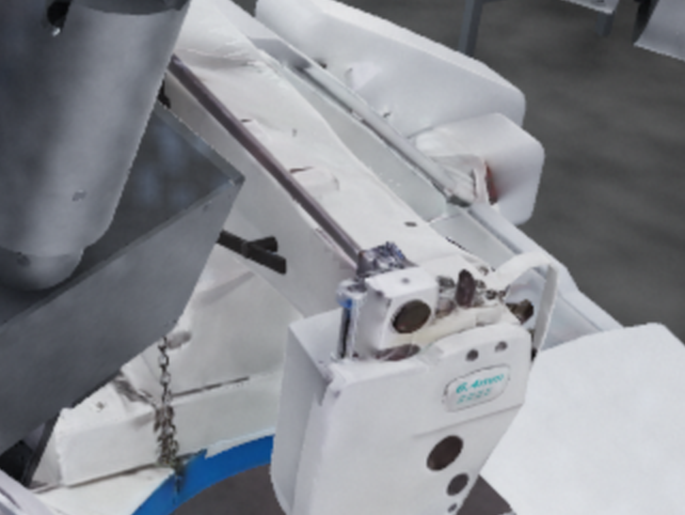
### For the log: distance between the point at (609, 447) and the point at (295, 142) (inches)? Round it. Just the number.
12

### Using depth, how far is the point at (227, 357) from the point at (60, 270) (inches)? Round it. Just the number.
21

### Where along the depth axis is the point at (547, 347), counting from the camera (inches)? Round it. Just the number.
39

